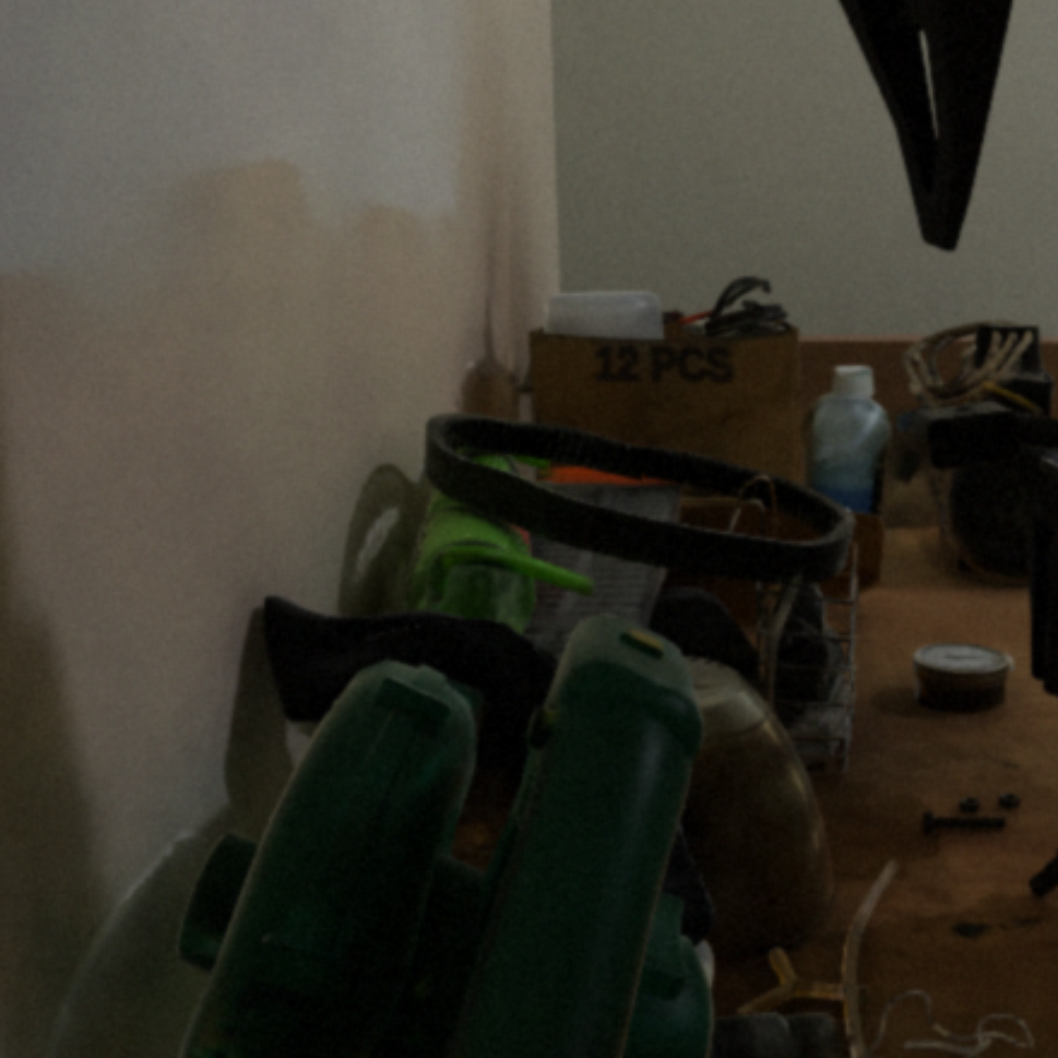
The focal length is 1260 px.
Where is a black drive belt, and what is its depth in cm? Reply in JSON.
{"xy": [486, 486], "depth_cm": 60.5}
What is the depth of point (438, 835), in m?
0.329
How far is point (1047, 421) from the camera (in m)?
0.557
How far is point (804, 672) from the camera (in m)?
0.666
